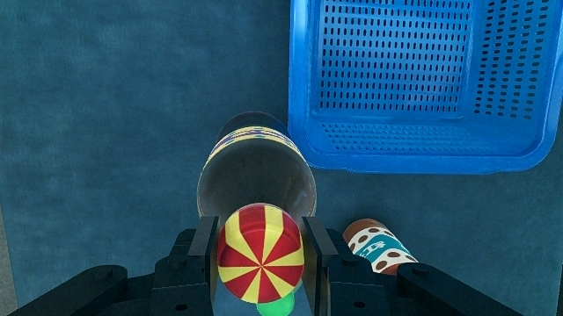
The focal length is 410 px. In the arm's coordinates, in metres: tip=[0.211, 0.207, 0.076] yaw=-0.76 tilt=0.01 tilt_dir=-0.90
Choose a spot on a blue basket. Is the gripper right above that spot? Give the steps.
Blue basket: pixel (500, 138)
Where the gripper would land: (260, 243)
Gap right in the picture ≈ 0.271 m
Gap up in the picture ≈ -0.001 m
Picture right, in the arm's axes = (cos(yaw), sin(yaw)) = (cos(-0.76), sin(-0.76)) = (0.725, -0.689)
Picture up, in the arm's axes = (-sin(yaw), cos(yaw)) = (0.689, 0.725)
Move = gap right · picture right + gap up · picture up = 0.271 · (0.725, -0.689) + (-0.001) · (0.689, 0.725) = (0.196, -0.187) m
Target = tip + move = (0.211, 0.207) + (0.196, -0.187) = (0.407, 0.020) m
Distance to move = √(0.196² + (-0.187)²) = 0.271 m
Lined up (within 0.02 m)? 0.271 ≥ 0.02, so no
